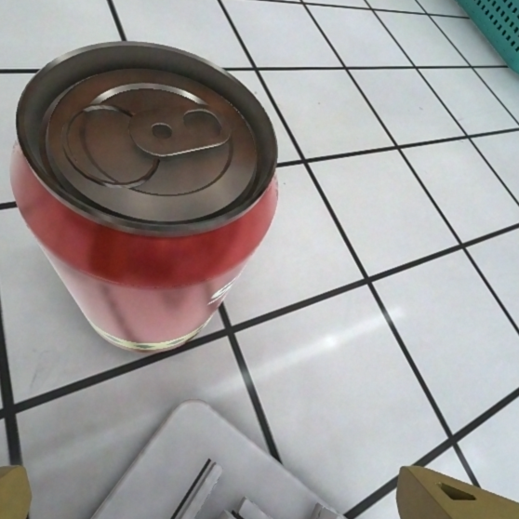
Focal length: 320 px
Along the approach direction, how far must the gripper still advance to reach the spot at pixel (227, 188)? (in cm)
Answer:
1.0 centimeters
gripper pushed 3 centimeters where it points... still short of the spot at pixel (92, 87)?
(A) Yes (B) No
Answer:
B
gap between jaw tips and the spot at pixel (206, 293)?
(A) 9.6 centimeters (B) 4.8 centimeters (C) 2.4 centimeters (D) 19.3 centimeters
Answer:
B
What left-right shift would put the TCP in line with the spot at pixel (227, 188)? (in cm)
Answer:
right 0.4 centimeters
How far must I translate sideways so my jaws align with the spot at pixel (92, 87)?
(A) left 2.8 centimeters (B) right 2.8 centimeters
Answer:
A
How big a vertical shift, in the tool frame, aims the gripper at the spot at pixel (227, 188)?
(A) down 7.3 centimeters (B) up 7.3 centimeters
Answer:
B
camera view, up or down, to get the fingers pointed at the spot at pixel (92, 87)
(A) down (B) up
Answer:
B
